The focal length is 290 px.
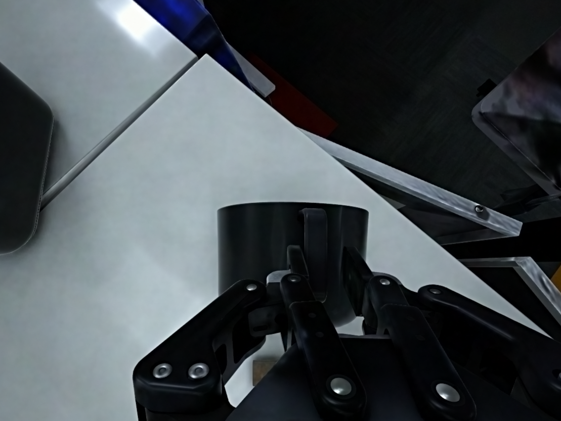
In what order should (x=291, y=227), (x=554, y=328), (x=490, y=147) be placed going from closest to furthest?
1. (x=291, y=227)
2. (x=554, y=328)
3. (x=490, y=147)

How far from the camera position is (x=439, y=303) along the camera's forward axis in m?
0.114

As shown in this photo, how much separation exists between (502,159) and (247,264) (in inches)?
68.92

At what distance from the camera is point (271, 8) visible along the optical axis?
5.244 ft

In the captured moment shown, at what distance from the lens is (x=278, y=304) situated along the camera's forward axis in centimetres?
11.8

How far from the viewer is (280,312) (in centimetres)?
12.0

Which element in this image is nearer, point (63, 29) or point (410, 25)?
point (63, 29)

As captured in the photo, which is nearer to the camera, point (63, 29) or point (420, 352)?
point (420, 352)

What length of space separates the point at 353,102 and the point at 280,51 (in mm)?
471

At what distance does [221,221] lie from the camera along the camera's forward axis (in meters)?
0.221

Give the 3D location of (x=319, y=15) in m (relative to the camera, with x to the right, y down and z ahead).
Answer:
(0.203, -1.041, 1.606)

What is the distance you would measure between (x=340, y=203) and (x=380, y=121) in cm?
133.5

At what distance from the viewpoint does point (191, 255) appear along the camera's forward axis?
0.305 meters

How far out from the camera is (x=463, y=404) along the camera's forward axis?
67 mm

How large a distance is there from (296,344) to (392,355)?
2.9cm

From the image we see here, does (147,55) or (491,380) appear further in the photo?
(147,55)

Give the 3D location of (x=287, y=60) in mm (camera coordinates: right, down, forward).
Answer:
(32, -779, 1545)

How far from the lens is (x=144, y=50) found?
1.138 feet

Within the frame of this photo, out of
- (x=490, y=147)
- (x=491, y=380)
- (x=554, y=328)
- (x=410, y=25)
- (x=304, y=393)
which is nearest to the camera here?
(x=304, y=393)

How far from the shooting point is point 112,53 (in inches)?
13.53

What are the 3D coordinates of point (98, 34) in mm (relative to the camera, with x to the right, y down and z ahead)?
(-219, -211, 347)

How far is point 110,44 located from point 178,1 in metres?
0.143

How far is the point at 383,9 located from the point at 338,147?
1.652 meters
